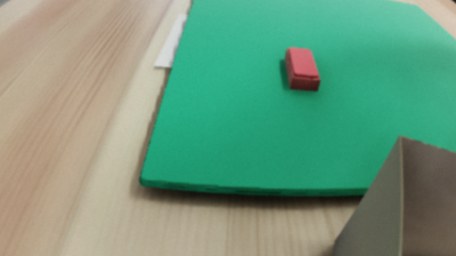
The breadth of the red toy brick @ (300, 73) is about seventeen millimetres.
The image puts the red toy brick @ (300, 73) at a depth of one hundred sixty-eight millimetres.
